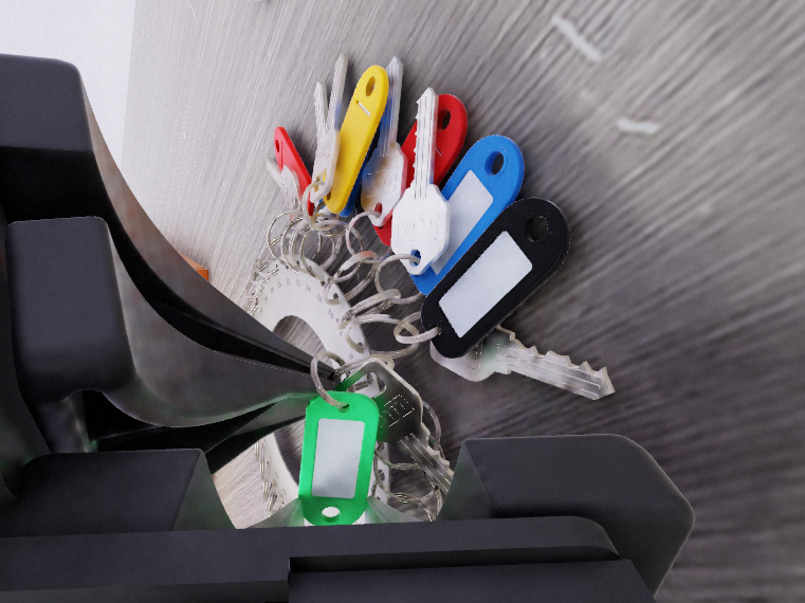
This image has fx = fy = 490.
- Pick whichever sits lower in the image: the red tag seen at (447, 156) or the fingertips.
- The fingertips are lower in the image.
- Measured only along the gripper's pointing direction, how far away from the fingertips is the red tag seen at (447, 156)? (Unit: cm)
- It's 3.8 centimeters.
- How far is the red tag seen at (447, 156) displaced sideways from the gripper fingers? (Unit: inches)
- Should be 1.4 inches to the right.
